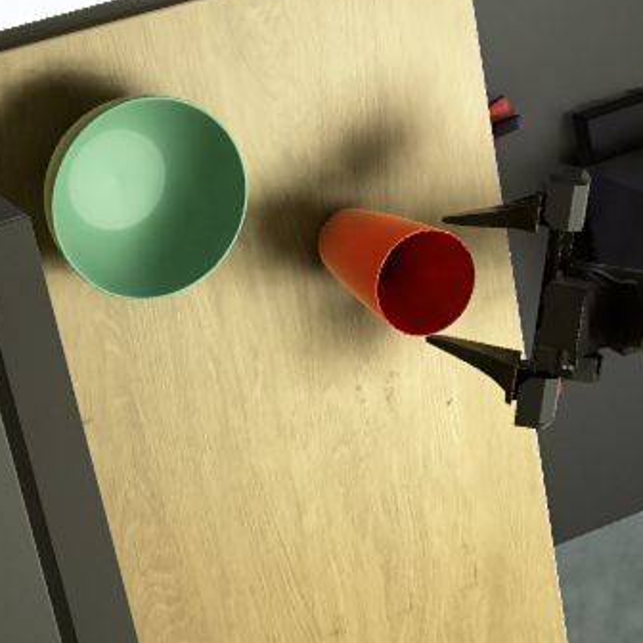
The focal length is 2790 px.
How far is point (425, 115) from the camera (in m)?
2.118
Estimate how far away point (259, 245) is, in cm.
207.7
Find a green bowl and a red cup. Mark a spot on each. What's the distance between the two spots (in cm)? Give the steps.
Green bowl: at (115, 205), depth: about 200.6 cm
Red cup: at (425, 253), depth: about 207.5 cm
Gap across the image: about 22.3 cm
Depth gap = 207.5 - 200.6 = 6.9 cm
Distance = sqrt(gap across the image^2 + depth gap^2) = sqrt(22.3^2 + 6.9^2) = 23.3 cm
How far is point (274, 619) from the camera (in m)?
2.166
